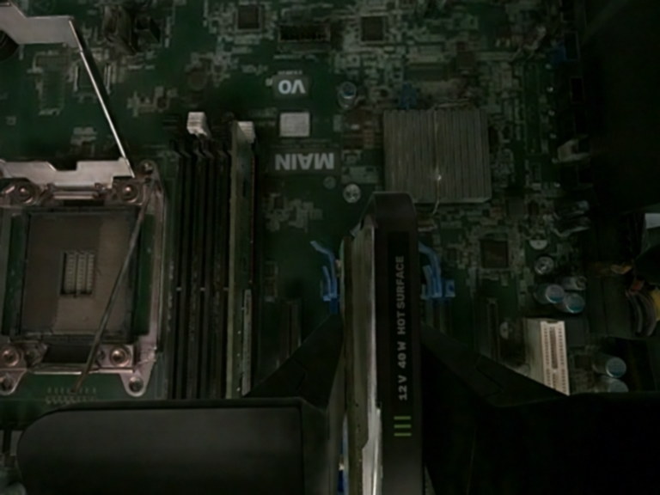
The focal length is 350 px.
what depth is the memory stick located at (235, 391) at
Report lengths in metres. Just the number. 0.122
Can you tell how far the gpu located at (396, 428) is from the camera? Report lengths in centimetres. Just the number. 7.3
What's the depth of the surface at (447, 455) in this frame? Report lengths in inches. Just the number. 2.7
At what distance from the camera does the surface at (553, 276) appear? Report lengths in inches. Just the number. 5.9
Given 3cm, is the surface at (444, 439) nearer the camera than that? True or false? false
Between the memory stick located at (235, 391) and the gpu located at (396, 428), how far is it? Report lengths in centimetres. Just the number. 6.9
